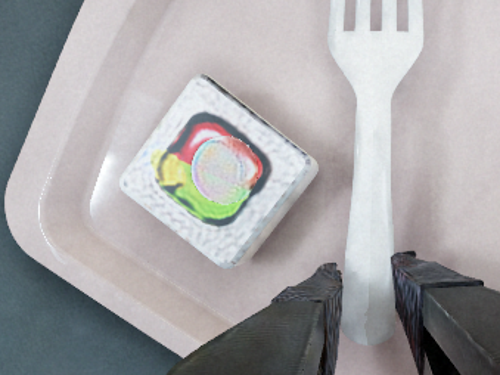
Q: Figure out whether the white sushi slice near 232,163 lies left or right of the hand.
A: Left, that's it.
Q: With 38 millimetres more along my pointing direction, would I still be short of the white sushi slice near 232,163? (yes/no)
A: No
